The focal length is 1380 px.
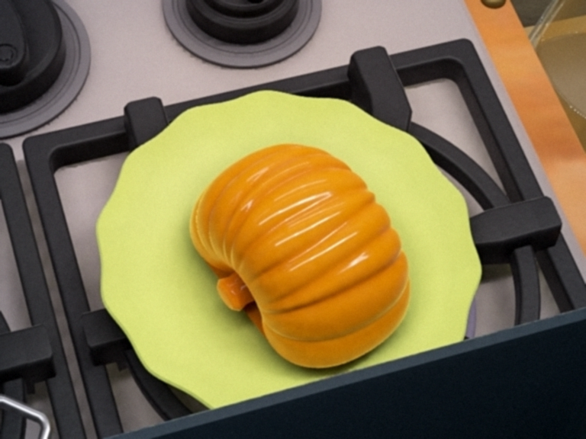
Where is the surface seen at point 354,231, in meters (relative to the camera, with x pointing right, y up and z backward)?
(0.016, -0.003, -0.350)

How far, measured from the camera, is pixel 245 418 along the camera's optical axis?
0.222 metres

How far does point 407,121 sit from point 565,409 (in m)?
0.168

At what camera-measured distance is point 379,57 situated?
0.424m

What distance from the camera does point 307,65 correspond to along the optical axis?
0.448m

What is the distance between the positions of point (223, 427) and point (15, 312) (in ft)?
0.621

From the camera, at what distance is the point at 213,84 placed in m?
0.442

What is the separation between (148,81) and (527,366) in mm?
231

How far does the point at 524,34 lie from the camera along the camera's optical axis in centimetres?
47.5

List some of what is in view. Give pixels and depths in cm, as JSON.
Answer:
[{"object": "orange pumpkin", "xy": [330, 275], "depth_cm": 34.7}]

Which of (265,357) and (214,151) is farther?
(214,151)

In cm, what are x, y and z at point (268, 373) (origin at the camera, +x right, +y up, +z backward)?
(-0.6, -4.1, -36.3)

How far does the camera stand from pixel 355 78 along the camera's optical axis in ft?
1.393

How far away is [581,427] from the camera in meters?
0.262

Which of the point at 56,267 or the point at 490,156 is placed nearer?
the point at 56,267

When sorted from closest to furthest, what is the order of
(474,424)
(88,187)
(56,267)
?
(474,424) → (56,267) → (88,187)

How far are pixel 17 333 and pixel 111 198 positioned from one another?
4.4 cm

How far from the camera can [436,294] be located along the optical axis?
379mm
